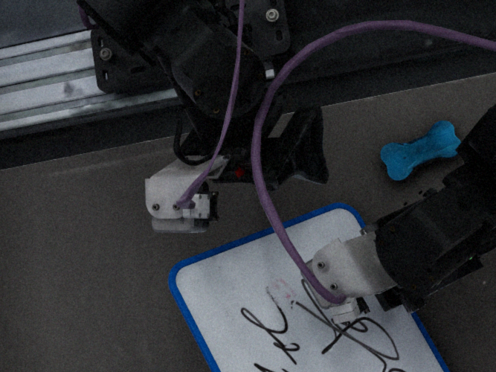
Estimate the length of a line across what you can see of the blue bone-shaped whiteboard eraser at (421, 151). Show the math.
True size ≈ 6.9 cm
Opposite edges: (386, 167), (455, 136)
Apparent size = sqrt((455 - 386)^2 + (167 - 136)^2) = 76 px
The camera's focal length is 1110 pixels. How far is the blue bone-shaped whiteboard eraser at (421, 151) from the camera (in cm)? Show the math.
Depth = focal length * true size / apparent size = 1110 * 6.9 / 76 = 100.8 cm
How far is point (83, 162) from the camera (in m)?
1.143
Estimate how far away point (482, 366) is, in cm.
101.7
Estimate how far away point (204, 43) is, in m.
0.785
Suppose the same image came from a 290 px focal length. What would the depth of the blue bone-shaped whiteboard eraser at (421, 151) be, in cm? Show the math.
Depth = focal length * true size / apparent size = 290 * 6.9 / 76 = 26.3 cm
